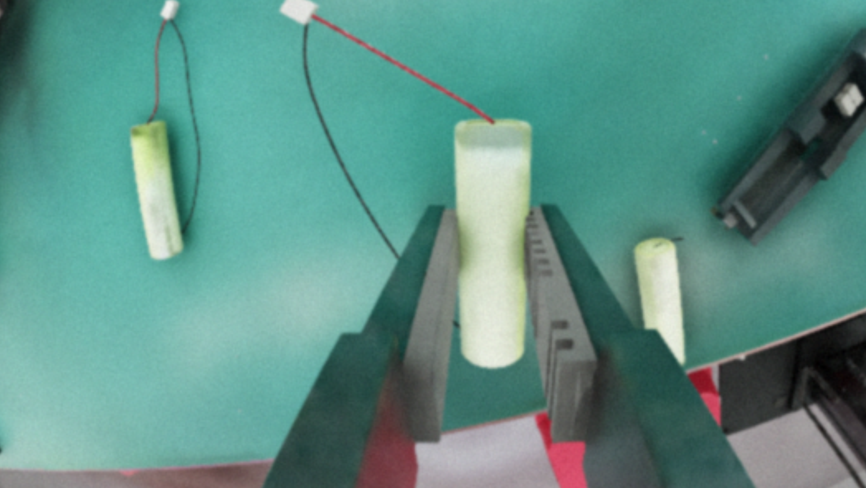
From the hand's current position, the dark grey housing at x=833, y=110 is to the right.
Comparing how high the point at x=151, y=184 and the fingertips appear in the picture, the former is higher.
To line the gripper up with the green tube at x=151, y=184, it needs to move 0.12 m left.
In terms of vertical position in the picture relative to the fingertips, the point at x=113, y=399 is further down.
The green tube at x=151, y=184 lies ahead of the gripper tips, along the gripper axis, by 0.04 m.
